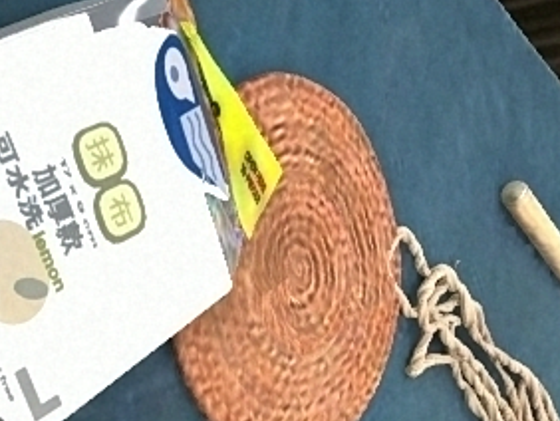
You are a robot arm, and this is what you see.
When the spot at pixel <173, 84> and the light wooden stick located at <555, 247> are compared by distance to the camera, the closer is the spot at pixel <173, 84>.
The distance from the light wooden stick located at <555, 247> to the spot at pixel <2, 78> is 40.6 cm.
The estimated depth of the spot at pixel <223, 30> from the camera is 42.3 cm.
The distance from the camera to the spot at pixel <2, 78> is 30.1 cm.
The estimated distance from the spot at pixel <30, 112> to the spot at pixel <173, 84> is 6.2 cm.
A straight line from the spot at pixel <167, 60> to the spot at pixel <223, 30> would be 7.3 cm long.
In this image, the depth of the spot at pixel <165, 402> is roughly 38.5 cm.
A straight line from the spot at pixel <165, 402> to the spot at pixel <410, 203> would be 19.1 cm long.
